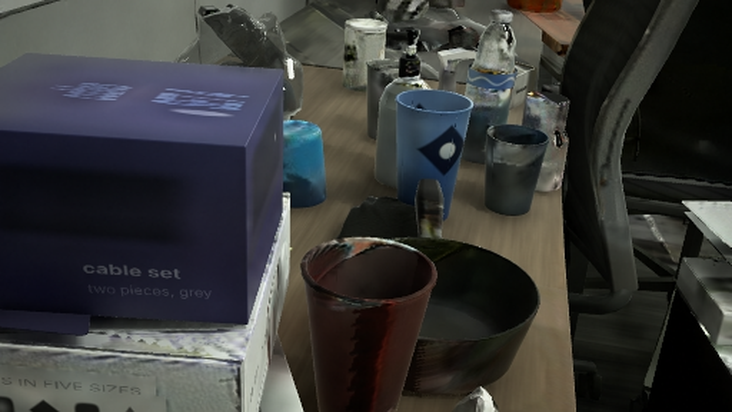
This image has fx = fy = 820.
The depth of the white container at column 368, row 46 is 136.6 cm.
In camera coordinates, the dark red cup at column 362, row 338 has a depth of 53.1 cm.
Measured from the camera, the spot at column 721, row 365 is 121.3 cm away.
The depth of the blue cup at column 428, row 126 is 87.3 cm.
From the viewpoint of this photo, the spot at column 236, row 211 is 42.9 cm away.
The spot at column 528, row 135 is at a depth of 98.4 cm.
The distance between the lens and the spot at column 508, row 354 is 64.4 cm.
